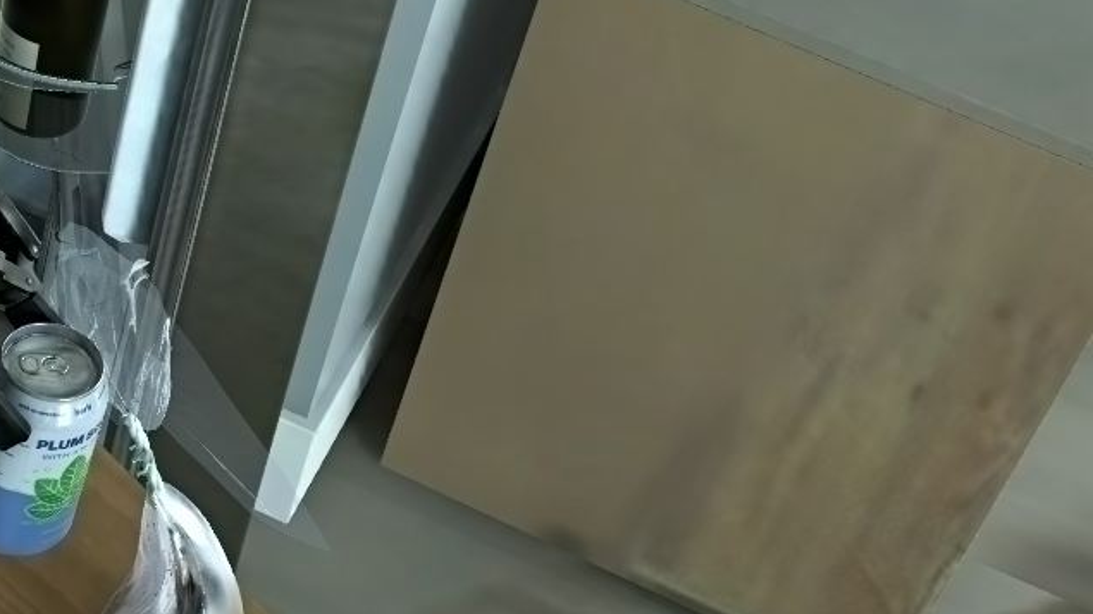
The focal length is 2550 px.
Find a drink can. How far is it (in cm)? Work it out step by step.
Location: (69, 396)
Edges: (3, 553), (60, 325)
Size in the image = √((60 - 3)² + (553 - 325)²) = 235 px
True size ≈ 12.7 cm
Depth = focal length × true size / size in the image = 2550 × 12.7 / 235 = 137.8 cm
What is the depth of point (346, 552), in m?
2.424
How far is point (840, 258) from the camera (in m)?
2.151
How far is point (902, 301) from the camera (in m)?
2.149
